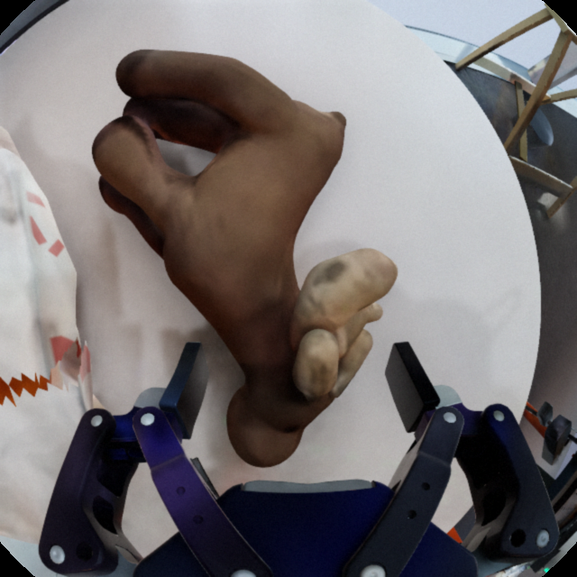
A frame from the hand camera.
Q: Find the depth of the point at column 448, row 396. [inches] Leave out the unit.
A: 3.2
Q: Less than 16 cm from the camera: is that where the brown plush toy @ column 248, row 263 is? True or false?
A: True
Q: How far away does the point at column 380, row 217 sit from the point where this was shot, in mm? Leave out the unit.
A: 140
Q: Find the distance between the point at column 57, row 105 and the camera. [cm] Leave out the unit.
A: 12.3
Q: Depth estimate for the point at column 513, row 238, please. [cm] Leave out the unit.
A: 14.3
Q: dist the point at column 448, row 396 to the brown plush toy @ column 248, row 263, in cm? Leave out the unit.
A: 8.9
